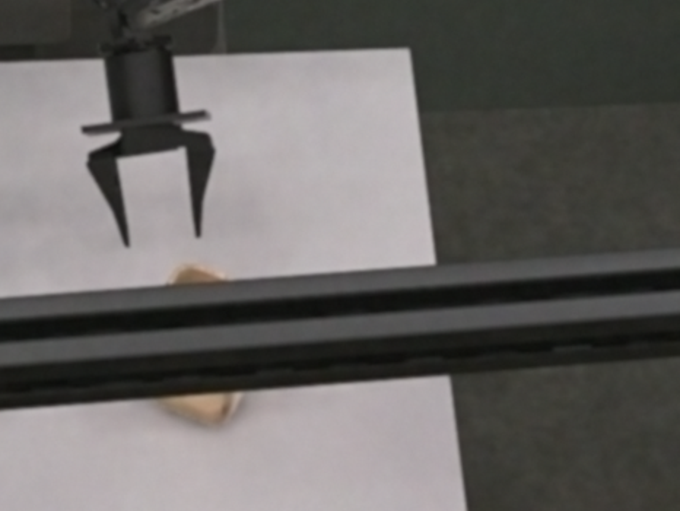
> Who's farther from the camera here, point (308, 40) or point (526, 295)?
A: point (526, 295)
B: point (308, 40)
B
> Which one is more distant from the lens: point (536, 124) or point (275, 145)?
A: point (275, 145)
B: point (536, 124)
B
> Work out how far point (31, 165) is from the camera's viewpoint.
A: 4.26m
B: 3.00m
A
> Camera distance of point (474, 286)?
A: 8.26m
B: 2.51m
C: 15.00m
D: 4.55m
B
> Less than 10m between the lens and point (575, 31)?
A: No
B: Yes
B
